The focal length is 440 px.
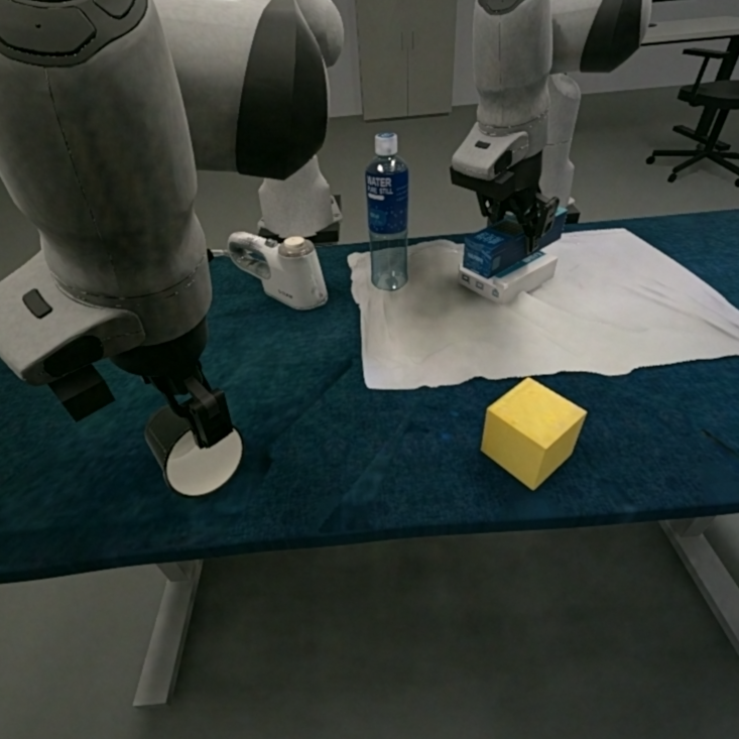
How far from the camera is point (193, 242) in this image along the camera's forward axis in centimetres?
25.8

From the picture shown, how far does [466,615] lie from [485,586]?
86mm

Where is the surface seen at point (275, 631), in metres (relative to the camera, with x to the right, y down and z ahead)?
(-0.219, 0.613, 1.042)

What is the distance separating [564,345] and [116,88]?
0.60m

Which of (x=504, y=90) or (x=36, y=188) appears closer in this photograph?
(x=36, y=188)

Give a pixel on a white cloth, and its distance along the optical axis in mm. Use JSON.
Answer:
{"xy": [627, 281], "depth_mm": 734}

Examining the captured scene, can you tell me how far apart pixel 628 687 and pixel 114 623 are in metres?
1.16

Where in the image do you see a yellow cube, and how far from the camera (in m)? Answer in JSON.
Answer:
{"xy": [541, 425], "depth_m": 0.439}

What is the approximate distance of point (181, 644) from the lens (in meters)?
1.02

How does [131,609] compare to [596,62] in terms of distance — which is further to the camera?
[131,609]

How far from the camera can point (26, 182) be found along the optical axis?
0.19 meters

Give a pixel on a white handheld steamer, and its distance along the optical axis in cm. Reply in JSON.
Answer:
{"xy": [302, 282], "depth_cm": 71.0}

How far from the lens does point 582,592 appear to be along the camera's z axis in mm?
1064

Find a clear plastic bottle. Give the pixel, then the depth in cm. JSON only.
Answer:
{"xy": [386, 276], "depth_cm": 73.2}

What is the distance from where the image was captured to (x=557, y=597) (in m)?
1.06

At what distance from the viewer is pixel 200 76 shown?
0.795ft

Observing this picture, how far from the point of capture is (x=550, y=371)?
59.0 centimetres

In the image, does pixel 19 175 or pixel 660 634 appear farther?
pixel 660 634

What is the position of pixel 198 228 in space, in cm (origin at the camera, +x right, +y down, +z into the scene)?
(-10.4, -8.6, 26.7)

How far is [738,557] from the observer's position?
110.2cm

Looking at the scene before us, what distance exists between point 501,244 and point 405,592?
2.809 feet
